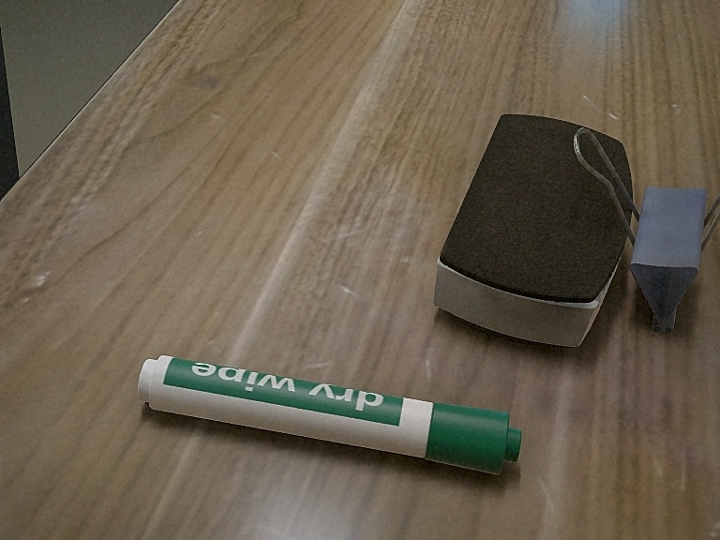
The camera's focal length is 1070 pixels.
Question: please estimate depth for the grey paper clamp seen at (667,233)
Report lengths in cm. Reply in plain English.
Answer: The estimated depth of the grey paper clamp seen at (667,233) from the camera is 37.6 cm.

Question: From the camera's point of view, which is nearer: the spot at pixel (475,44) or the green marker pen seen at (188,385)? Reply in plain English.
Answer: Of the spot at pixel (475,44) and the green marker pen seen at (188,385), the one in front from the camera's view is the green marker pen seen at (188,385).

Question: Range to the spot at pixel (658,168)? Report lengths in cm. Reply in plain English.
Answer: The range from the camera to the spot at pixel (658,168) is 46.5 cm.

